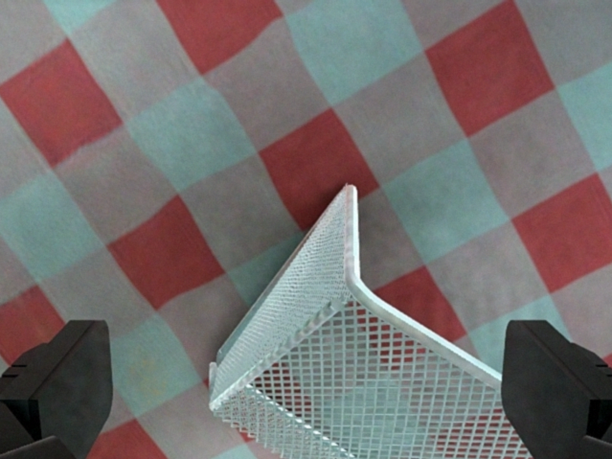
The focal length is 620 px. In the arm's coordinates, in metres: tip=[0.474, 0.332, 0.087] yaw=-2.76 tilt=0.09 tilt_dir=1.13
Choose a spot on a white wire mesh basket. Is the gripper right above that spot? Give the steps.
White wire mesh basket: at (253, 325)
Where the gripper would land: (320, 199)
Offset right in the picture ≈ -0.030 m
Offset up in the picture ≈ -0.055 m
Picture right, in the arm's axes = (cos(yaw), sin(yaw)) = (cos(-2.76), sin(-2.76)) = (-0.928, -0.372)
Picture up, in the arm's axes = (-sin(yaw), cos(yaw)) = (0.372, -0.928)
Move = offset right × picture right + offset up × picture up = -0.030 × (-0.928, -0.372) + (-0.055) × (0.372, -0.928) = (0.007, 0.062) m
Goal = tip + move = (0.474, 0.332) + (0.007, 0.062) = (0.481, 0.394) m
Length of the move = √(0.007² + 0.062²) = 0.062 m
Lined up (within 0.02 m)? 0.062 ≥ 0.02, so no
